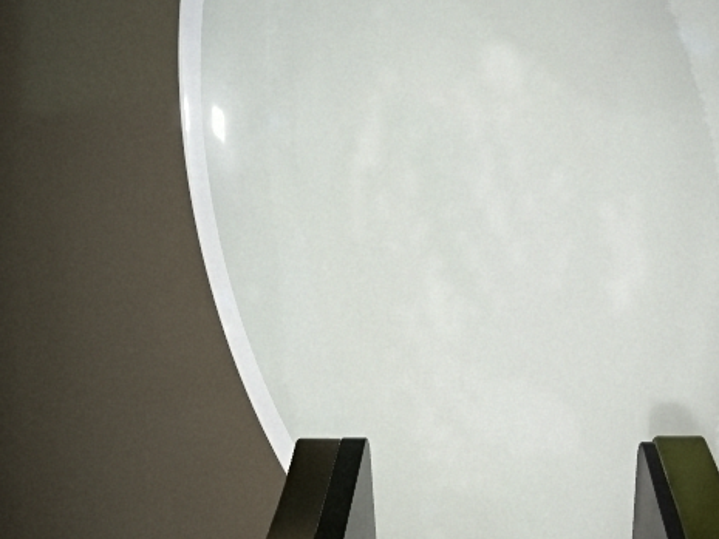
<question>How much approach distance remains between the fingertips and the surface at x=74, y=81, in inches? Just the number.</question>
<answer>13.3</answer>
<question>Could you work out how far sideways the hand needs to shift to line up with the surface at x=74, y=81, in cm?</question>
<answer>left: 16.5</answer>
